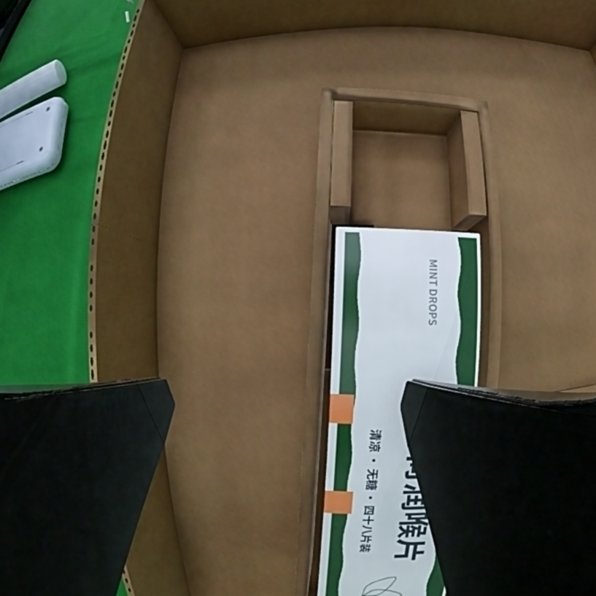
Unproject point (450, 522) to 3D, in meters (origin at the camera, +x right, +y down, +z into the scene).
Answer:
(0.030, 0.046, 0.064)

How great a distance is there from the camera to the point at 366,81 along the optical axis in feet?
0.714

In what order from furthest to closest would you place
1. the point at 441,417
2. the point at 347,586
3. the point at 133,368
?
the point at 133,368, the point at 347,586, the point at 441,417

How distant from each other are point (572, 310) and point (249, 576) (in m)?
0.265

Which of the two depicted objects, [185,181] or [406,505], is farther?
[185,181]

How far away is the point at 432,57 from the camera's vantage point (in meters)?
0.215

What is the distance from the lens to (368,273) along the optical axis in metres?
0.139

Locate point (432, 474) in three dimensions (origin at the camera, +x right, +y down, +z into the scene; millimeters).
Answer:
(30, 40, 76)

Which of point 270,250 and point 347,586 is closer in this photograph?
point 347,586

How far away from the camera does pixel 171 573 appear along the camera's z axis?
0.189 m

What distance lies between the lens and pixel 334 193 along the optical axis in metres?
0.156

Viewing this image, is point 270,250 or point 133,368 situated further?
point 270,250

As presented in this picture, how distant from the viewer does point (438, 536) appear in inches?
2.72

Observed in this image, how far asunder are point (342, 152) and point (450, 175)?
0.061m

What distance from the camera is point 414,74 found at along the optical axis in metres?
0.215

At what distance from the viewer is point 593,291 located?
0.193m

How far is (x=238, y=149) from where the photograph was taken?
0.730 ft

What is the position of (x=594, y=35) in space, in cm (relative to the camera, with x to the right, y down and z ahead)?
(22.9, -20.2, 18.1)

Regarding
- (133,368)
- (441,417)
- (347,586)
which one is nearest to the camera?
(441,417)

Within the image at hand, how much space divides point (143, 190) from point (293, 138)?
0.095 m

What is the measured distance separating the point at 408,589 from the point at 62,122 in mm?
368

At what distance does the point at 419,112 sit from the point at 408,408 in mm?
137

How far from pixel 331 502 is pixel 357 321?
2.84 inches
